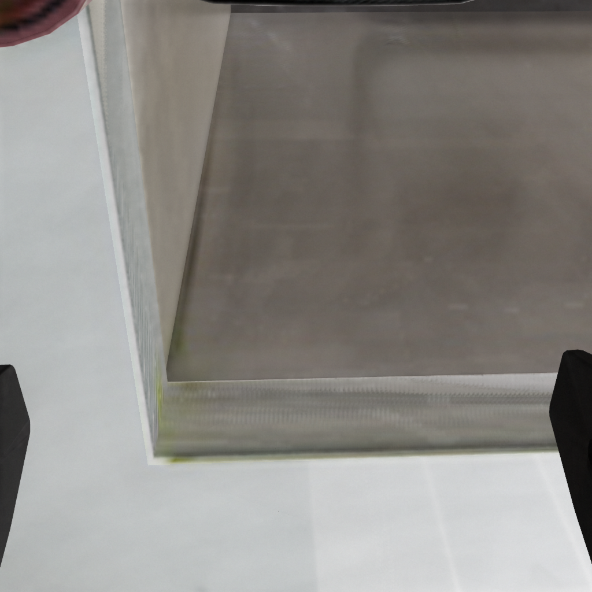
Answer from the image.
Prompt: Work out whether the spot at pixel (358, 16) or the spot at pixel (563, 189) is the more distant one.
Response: The spot at pixel (358, 16)

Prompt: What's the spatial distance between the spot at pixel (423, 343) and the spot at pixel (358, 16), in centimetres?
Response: 61.1 cm

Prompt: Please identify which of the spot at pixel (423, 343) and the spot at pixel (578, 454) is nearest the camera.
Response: The spot at pixel (578, 454)

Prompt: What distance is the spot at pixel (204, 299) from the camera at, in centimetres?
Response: 30.9 cm

